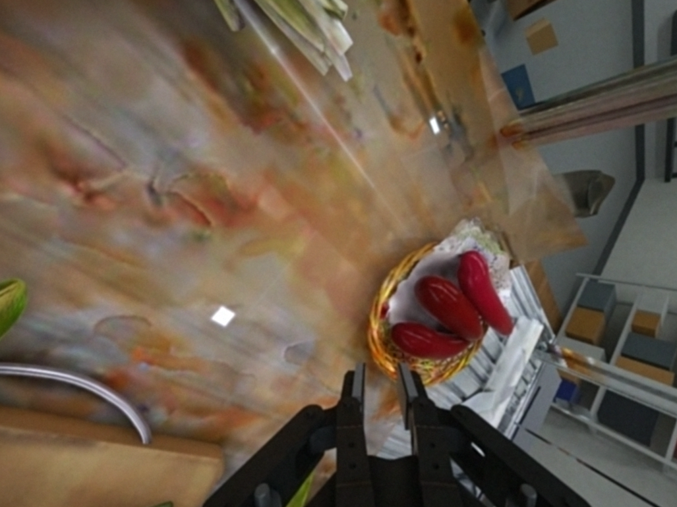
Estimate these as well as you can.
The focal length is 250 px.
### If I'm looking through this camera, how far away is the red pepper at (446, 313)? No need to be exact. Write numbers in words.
Twenty-five centimetres.

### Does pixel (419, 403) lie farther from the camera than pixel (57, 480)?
No.

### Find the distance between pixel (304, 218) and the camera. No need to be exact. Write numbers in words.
Twenty-three centimetres.

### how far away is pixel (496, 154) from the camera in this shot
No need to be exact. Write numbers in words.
Twenty-six centimetres.

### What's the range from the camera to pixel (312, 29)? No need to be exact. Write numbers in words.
Sixteen centimetres.

